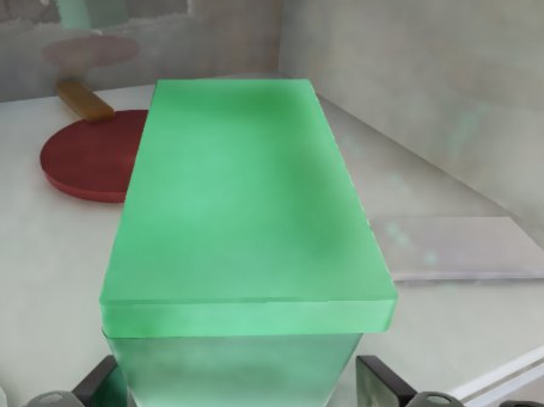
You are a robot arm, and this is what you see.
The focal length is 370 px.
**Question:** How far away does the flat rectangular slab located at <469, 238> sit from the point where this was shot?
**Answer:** 9.8 in

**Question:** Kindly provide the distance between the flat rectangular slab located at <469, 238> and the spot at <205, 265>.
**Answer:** 7.9 in

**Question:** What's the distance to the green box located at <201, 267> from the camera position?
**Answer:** 4.1 in

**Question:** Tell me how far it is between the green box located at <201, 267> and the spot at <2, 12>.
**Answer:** 16.5 in

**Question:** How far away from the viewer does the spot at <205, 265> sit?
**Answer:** 4.1 in

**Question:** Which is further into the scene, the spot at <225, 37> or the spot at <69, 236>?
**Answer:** The spot at <225, 37>

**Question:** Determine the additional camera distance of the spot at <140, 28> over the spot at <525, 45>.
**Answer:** 6.7 in

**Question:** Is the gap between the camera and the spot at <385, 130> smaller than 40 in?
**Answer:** Yes

